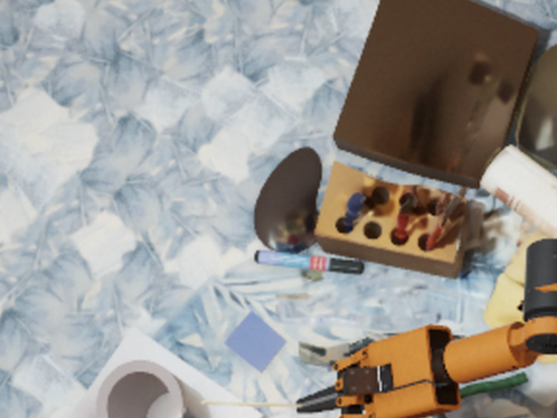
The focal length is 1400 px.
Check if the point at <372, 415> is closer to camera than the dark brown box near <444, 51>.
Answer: Yes
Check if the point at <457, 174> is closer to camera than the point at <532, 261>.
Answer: No
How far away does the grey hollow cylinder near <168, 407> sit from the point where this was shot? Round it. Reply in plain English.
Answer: Roughly 1.8 m from the viewpoint.
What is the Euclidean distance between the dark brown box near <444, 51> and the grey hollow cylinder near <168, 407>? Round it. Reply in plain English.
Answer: It's about 0.6 m.
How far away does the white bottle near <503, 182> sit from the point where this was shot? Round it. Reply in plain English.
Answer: Somewhere near 1.7 m.
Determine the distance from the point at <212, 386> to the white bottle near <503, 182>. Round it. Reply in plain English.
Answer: 0.4 m
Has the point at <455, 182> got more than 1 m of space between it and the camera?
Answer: Yes
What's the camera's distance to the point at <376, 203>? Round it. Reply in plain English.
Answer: Depth: 1.8 m.
